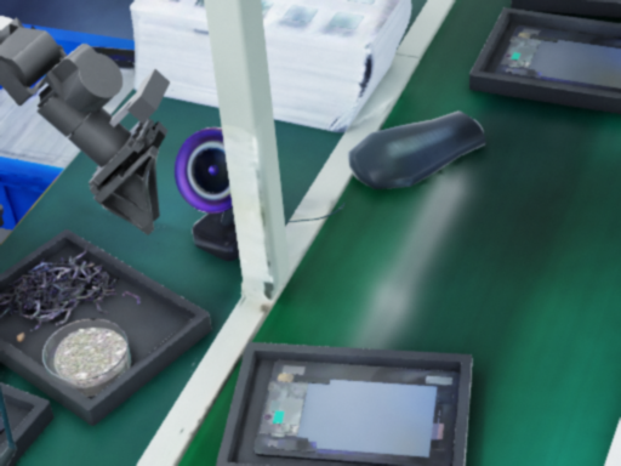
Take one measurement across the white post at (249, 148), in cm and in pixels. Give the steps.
Real span ≈ 6.9 cm
Edge pixels: (225, 152), (276, 145)
Span in the image = √((276 - 225)² + (152 - 145)²) = 51 px
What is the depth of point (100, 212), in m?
2.018
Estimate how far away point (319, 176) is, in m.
2.039
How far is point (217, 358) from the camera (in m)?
1.760
